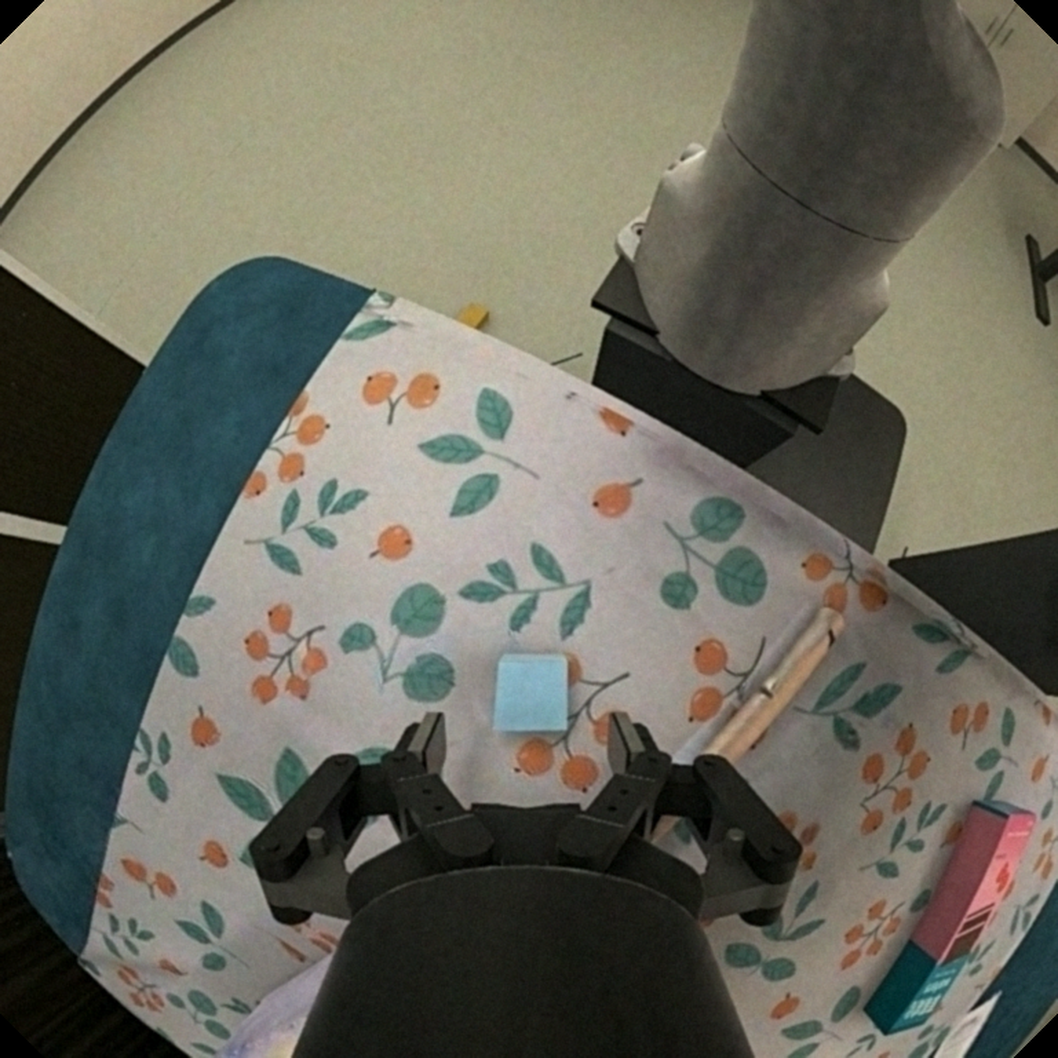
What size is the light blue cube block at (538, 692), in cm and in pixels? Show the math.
True span ≈ 3.4 cm
Opposite edges: (495, 692), (567, 692)
Apparent span = 567 - 495 = 72 px
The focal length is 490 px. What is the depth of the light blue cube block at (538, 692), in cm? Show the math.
Distance from the camera = focal length × true span / apparent span = 490 × 3.4 / 72 = 23.1 cm
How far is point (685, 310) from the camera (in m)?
0.26
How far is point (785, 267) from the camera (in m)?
0.18
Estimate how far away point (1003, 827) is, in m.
0.19
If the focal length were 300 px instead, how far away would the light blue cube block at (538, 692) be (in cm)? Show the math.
Distance from the camera = focal length × true span / apparent span = 300 × 3.4 / 72 = 14.2 cm
